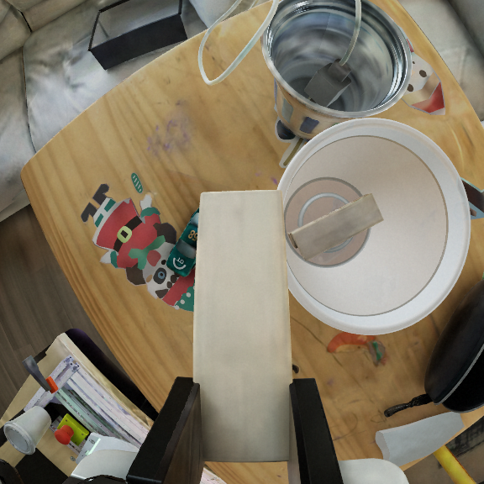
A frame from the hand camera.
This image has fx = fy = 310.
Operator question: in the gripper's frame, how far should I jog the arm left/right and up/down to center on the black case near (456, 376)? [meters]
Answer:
0.19 right, 0.11 down
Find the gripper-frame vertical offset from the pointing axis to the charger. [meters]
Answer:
0.15 up
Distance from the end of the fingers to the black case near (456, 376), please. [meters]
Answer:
0.27
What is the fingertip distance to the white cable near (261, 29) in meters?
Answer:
0.19
